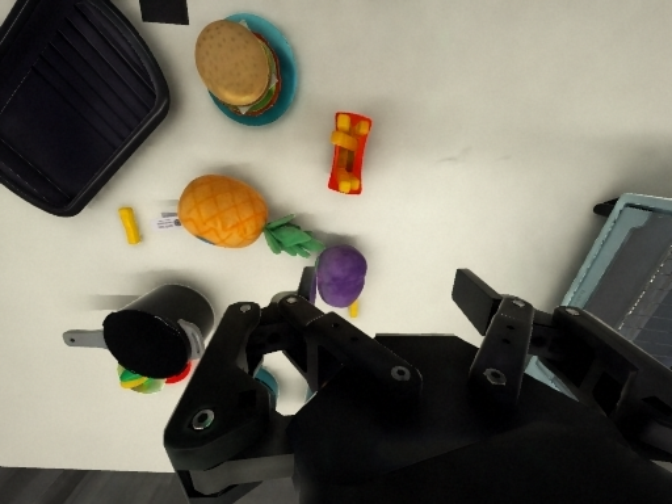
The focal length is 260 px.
**How far does the camera sit from the purple plush eggplant at (341, 288) in inches? Answer in a sentence.**
From where the picture was taken, the purple plush eggplant at (341, 288) is about 12.7 inches away.

**How far does the camera sit from the black saucepan at (139, 331) in inches? Answer in a sentence.**
From where the picture was taken, the black saucepan at (139, 331) is about 15.2 inches away.

**How far does the camera sit from the toy hamburger at (223, 59) in inches? Answer in a sentence.**
From where the picture was taken, the toy hamburger at (223, 59) is about 9.0 inches away.

**How far does the camera sit from the toy french fry at (352, 143) in inches? Answer in a sentence.**
From where the picture was taken, the toy french fry at (352, 143) is about 10.9 inches away.

**How far does the camera sit from the spot at (336, 68) in inches? Answer in a sentence.**
From where the picture was taken, the spot at (336, 68) is about 11.4 inches away.

**How far does the camera sit from the spot at (457, 398) in inches? Answer in a sentence.**
From where the picture was taken, the spot at (457, 398) is about 2.8 inches away.

**What depth does the camera see the orange plush pineapple at (234, 202) at in inches? Answer in a sentence.**
The depth of the orange plush pineapple at (234, 202) is 10.9 inches.

**Of the two, the spot at (284, 129) and the spot at (484, 421), which is closest to the camera? Answer in a sentence.**
For the spot at (284, 129) versus the spot at (484, 421), closer to the camera is the spot at (484, 421).

